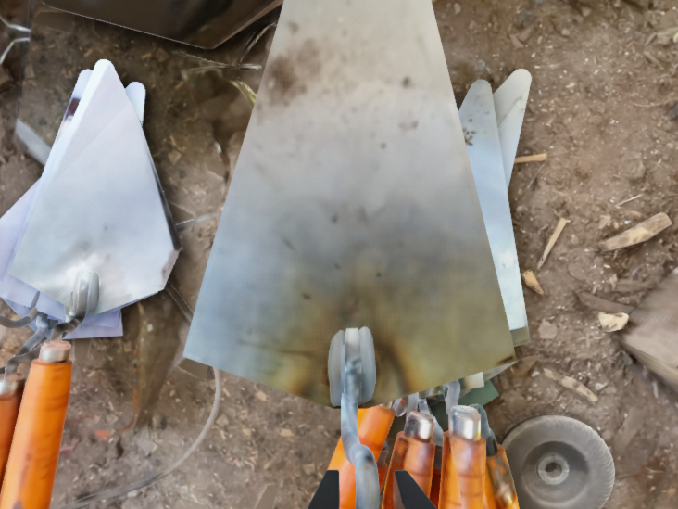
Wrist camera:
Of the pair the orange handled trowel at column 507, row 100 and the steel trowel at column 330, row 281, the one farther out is the orange handled trowel.
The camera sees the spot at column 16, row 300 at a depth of 32.2 centimetres.
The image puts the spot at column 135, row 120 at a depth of 29.6 centimetres.
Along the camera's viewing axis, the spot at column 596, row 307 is 32.6 centimetres out.
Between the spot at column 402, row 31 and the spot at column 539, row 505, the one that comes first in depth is the spot at column 402, row 31.
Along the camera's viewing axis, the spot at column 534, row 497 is 32.5 centimetres out.
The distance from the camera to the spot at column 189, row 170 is 31.5 centimetres.
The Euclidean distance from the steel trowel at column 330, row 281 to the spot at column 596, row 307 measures 28.6 centimetres.
